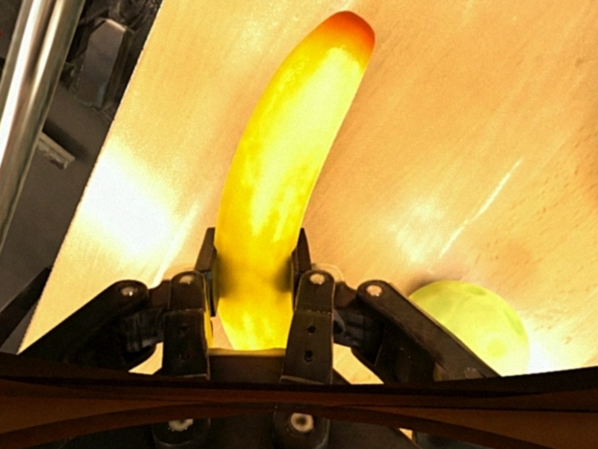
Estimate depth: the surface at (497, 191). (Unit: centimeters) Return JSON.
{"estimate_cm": 21.6}

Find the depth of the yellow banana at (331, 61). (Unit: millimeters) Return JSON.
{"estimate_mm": 125}

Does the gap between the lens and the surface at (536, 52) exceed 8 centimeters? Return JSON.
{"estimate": true}

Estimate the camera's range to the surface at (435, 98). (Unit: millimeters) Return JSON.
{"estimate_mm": 190}

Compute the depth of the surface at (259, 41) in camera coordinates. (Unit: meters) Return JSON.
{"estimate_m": 0.171}

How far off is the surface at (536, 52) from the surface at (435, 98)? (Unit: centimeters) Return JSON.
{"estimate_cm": 4.7}

